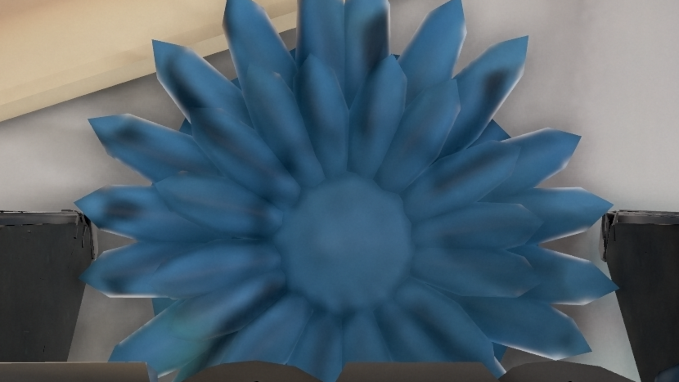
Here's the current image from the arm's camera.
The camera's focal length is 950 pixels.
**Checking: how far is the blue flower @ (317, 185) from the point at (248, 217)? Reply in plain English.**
About 0.8 centimeters.

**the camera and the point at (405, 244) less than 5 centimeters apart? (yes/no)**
No.

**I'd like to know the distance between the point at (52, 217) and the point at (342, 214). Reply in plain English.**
Roughly 3.0 centimeters in a straight line.

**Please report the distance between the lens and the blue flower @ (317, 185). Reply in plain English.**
Roughly 10.1 centimeters from the viewpoint.

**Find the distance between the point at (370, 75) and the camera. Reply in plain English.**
It's 10.1 centimeters away.

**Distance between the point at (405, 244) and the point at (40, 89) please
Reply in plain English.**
Roughly 4.6 centimeters.

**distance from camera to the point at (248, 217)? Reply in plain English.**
Somewhere near 9.9 centimeters.

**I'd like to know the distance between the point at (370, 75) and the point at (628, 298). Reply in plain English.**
About 3.6 centimeters.

